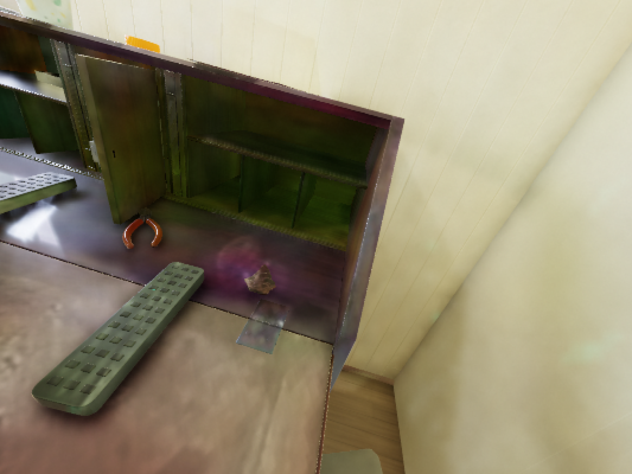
What distance is the brown jagged scrap at pixel column 259, row 283 from the camera at?
A. 526 millimeters
B. 330 millimeters
=> B
Pixel column 593, row 15 — depth?
A. 792 millimeters
B. 468 millimeters
C. 277 millimeters
D. 164 millimeters
=> B
Is pixel column 336, row 316 more remote from the camera than pixel column 184, row 428?
A. Yes
B. No
=> A
distance from camera to pixel column 567, row 175?
A. 532 millimeters
B. 901 millimeters
=> A
